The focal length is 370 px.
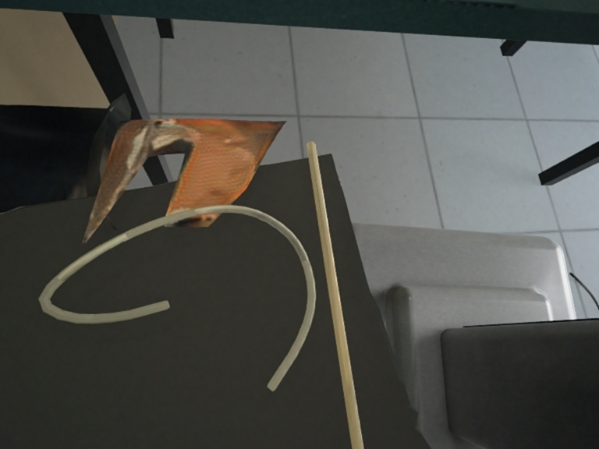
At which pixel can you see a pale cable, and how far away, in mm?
(278, 374), 190 mm

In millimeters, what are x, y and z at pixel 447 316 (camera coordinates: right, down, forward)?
(248, 155, 619)

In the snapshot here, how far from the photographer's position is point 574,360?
366mm

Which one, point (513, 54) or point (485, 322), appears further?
point (513, 54)

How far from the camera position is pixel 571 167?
107.0 centimetres

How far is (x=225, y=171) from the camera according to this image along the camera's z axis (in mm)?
229

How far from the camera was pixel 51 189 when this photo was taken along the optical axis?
0.767ft

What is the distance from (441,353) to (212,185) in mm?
523

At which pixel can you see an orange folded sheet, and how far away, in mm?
[220, 152], 232 mm

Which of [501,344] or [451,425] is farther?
[451,425]

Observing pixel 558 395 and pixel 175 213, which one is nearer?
pixel 175 213

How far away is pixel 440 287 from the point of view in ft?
2.185

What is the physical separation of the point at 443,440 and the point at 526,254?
39.0cm

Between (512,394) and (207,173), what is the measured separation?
0.446 m

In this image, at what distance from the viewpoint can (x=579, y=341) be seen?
361 millimetres

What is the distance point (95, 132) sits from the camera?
0.248m

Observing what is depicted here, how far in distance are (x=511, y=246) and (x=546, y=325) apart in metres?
0.354

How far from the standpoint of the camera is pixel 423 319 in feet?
2.002

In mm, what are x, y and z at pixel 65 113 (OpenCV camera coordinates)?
(-150, -71, 237)
